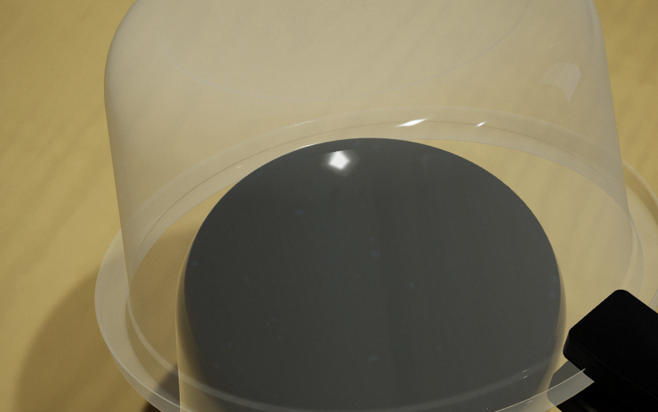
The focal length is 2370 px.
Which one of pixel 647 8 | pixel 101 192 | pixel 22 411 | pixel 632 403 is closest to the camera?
pixel 632 403

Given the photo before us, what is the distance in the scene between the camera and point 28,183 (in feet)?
2.37

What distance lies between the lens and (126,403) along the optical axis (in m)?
0.67

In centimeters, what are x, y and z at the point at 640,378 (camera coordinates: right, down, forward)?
(6.9, 3.8, 52.1)

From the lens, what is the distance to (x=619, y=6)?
2.529ft

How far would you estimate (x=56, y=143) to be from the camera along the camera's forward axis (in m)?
0.73

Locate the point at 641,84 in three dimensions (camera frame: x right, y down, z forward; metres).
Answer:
(0.099, -0.038, 0.750)

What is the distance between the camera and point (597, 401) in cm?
53.5

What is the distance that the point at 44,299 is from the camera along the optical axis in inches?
27.35

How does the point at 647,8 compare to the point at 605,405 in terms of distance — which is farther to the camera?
the point at 647,8

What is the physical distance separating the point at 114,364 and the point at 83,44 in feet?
0.41

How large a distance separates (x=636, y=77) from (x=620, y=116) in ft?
0.06

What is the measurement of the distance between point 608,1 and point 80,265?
198mm

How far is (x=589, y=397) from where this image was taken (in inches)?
21.10

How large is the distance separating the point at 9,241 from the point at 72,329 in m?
0.04

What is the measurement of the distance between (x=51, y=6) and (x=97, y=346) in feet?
0.44

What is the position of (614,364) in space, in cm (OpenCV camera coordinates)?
(6.3, 3.5, 52.3)

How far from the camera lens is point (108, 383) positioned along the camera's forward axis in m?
0.68

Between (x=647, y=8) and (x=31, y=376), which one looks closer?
(x=31, y=376)

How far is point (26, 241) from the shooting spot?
2.322 ft

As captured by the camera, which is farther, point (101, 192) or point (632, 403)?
point (101, 192)

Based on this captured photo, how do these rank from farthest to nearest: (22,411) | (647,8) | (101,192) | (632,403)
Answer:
(647,8) → (101,192) → (22,411) → (632,403)
